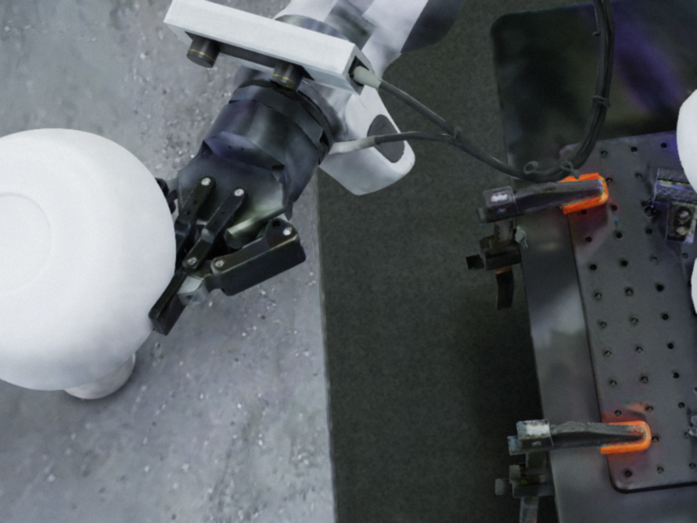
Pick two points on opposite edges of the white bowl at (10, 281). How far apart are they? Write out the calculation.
True size ≈ 16.6 cm
Edges: (0, 378), (91, 133)
Size in pixels = √((91 − 0)² + (378 − 133)²) = 261 px
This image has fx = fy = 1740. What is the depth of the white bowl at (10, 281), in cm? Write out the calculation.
Depth = focal length × true size / size in pixels = 1740 × 16.6 / 261 = 110.7 cm
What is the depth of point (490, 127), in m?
2.46
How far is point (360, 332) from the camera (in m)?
2.37
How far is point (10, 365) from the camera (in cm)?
109.5
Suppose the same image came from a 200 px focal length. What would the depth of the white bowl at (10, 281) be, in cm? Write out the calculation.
Depth = focal length × true size / size in pixels = 200 × 16.6 / 261 = 12.7 cm
